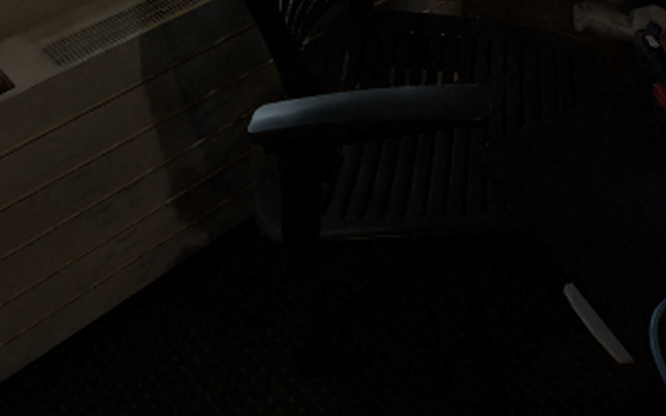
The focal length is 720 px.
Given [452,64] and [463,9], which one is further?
[463,9]

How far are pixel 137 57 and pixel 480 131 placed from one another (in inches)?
19.09

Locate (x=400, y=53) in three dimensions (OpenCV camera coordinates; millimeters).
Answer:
(109, -249, 1148)

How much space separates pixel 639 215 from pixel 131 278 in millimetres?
908

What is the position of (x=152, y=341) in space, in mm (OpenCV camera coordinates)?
(-316, 235, 1373)

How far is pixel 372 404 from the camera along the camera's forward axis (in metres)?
1.22

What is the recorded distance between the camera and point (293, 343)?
131.3cm

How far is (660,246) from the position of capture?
1.726ft

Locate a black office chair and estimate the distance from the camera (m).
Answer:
(295, 152), 0.721 m

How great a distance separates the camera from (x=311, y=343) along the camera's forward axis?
1.24m

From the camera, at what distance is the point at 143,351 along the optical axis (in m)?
1.36

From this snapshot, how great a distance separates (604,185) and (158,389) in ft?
3.14

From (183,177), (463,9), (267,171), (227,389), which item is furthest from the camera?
(463,9)

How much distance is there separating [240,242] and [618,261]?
1.02 metres

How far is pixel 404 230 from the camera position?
0.88 metres

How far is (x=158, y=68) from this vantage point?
104.1 centimetres

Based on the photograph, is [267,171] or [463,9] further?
[463,9]

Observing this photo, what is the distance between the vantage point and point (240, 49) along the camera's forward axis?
1112mm
